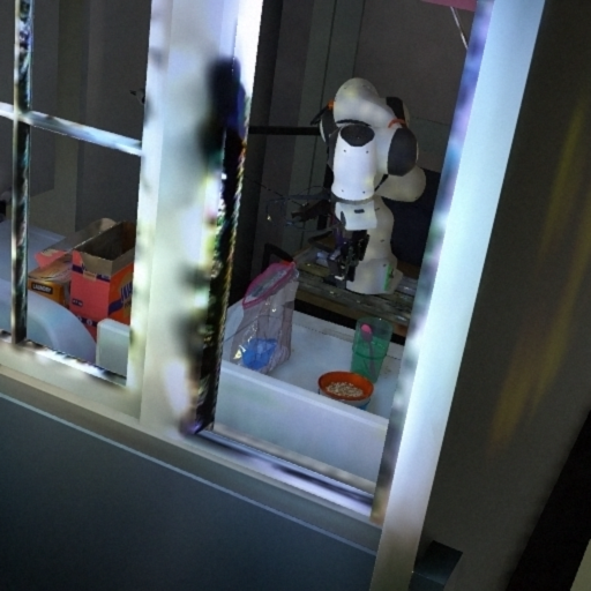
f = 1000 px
Query: Is the gap between the camera and the green translucent cup at (372, 356) smaller than 100 centimetres?
Result: no
Query: Where along the depth axis is the orange bowl at (359, 383), counting from the camera? Roughly is fine. Write numbers in words.
Result: two hundred seventeen centimetres
Query: How distant is the surface at (291, 364) from the orange bowl at (359, 383)? Roughly is fine. Write numbers in words.
Result: twenty-one centimetres
Query: How far is the surface at (322, 389) located from the green translucent cup at (372, 356)? Roughly is fine. Write numbers in words.
Result: eighteen centimetres
